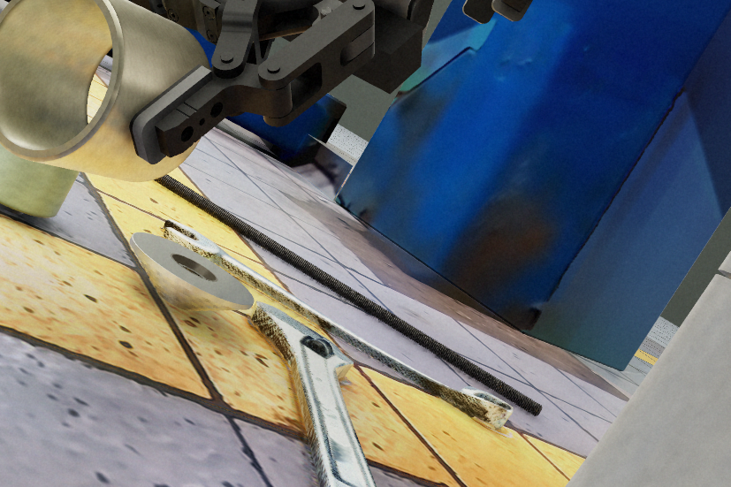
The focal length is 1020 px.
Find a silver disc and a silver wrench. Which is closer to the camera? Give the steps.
Silver disc: at (187, 270), depth ≈ 53.5 cm
Silver wrench: at (494, 409), depth ≈ 67.1 cm
Compare the depths: 53.5 < 67.1
Closer to the camera: silver disc
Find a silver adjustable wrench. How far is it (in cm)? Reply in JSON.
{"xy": [332, 427], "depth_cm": 46.6}
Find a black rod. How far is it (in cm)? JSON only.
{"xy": [468, 369], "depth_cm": 80.2}
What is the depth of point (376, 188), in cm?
145.9
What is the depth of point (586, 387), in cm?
110.9
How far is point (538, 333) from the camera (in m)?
1.266
